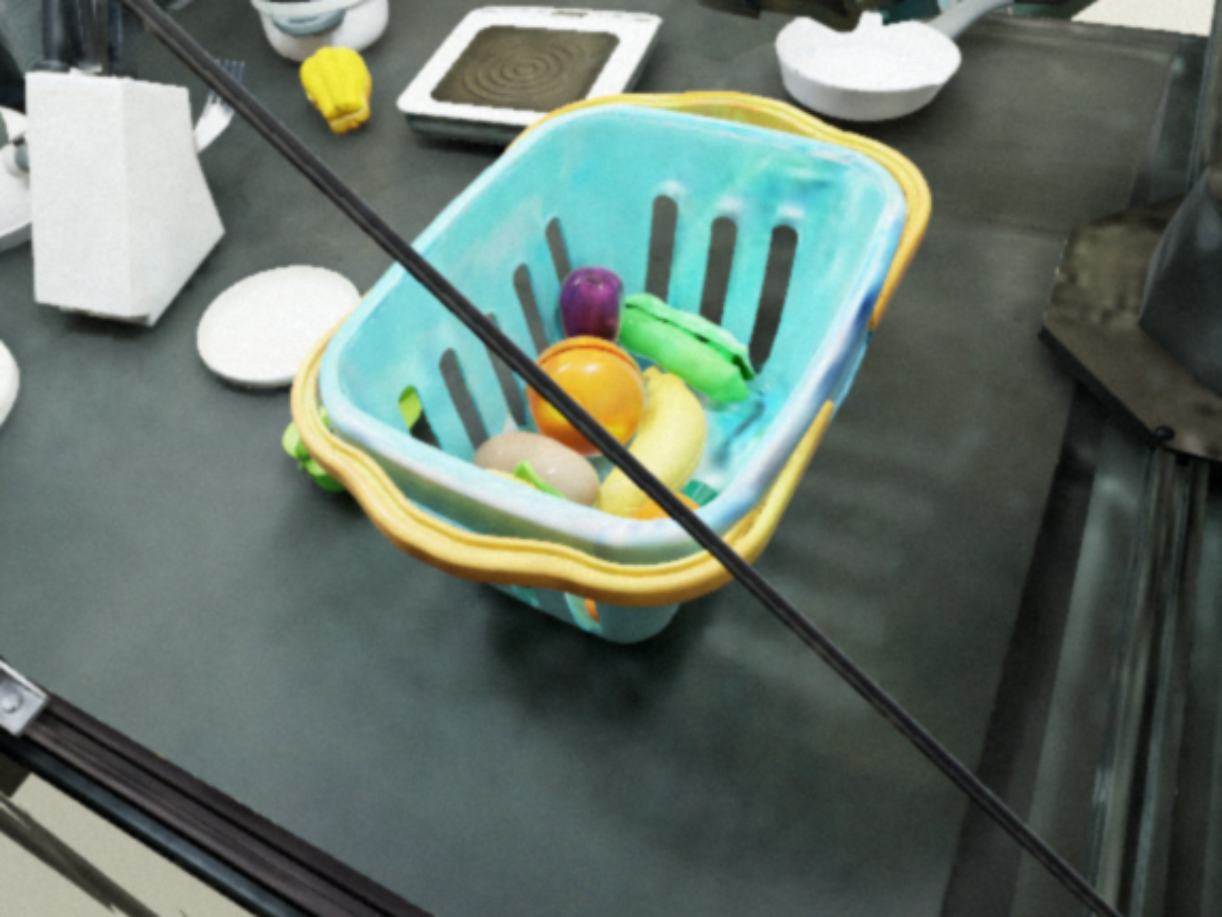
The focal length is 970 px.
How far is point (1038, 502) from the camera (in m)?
0.444
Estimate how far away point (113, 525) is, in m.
0.510
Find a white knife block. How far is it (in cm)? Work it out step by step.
Pixel: (94, 164)
Opposite edges: (121, 78), (132, 322)
Size in pixels = √((132 - 121)² + (322 - 78)²) = 244 px
Real size ≈ 13.9 cm
Distance = focal length · real size / size in pixels = 970 · 13.9 / 244 = 55.3 cm
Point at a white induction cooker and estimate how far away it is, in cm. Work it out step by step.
Pixel: (552, 71)
Opposite edges: (420, 70), (636, 82)
Size in pixels = √((636 - 420)² + (82 - 70)²) = 216 px
Real size ≈ 15.8 cm
Distance = focal length · real size / size in pixels = 970 · 15.8 / 216 = 71.0 cm
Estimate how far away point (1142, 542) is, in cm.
40.8
